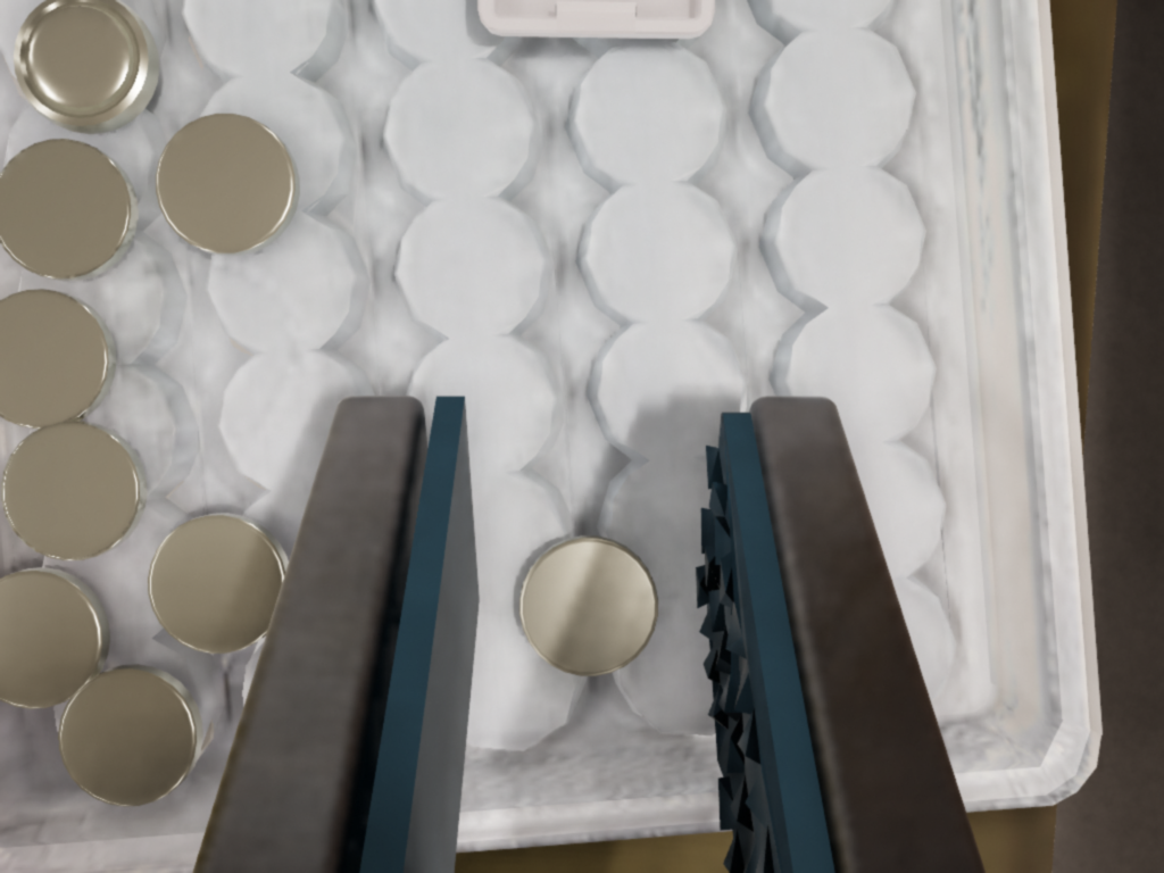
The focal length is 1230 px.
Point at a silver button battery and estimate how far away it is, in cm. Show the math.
Pixel: (71, 193)
Endpoints: (69, 138), (69, 280)
Size in pixels = 280 − 138 = 142 px
True size ≈ 1.1 cm
Distance from the camera = focal length × true size / size in pixels = 1230 × 1.1 / 142 = 9.5 cm
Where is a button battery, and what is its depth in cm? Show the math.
Pixel: (616, 610)
Endpoints: (588, 535), (588, 676)
Size in pixels = 676 − 535 = 141 px
True size ≈ 1.2 cm
Distance from the camera = focal length × true size / size in pixels = 1230 × 1.2 / 141 = 10.5 cm
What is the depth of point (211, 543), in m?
0.100
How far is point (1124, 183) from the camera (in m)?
0.555
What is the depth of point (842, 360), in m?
0.103
